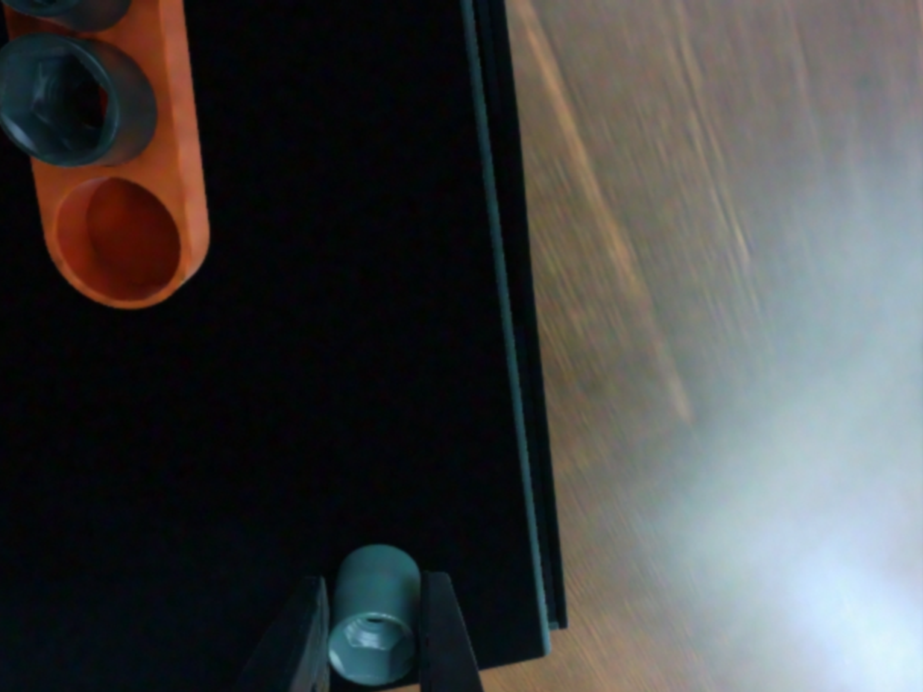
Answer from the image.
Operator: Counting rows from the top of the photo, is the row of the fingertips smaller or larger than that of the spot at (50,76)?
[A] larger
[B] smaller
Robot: [A] larger
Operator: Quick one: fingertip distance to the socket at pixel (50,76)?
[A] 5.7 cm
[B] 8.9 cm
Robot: [B] 8.9 cm
